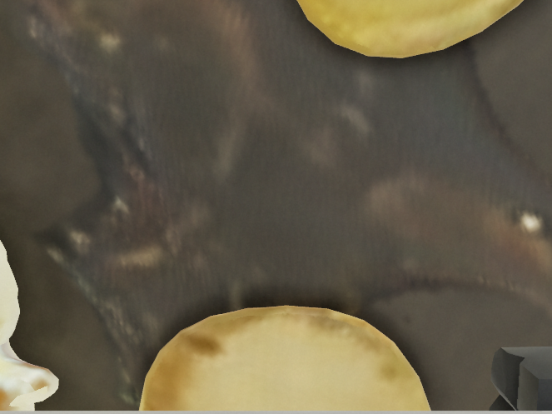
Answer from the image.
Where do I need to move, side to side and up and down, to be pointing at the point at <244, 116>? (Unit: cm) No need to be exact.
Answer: Right: 0 centimeters / up: 4 centimeters.
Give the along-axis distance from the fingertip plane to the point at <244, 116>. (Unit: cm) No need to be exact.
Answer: About 10 centimeters.
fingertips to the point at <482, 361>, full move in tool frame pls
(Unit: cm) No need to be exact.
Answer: Right: 7 centimeters / down: 3 centimeters / forward: 10 centimeters.
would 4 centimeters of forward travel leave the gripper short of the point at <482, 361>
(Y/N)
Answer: Y.
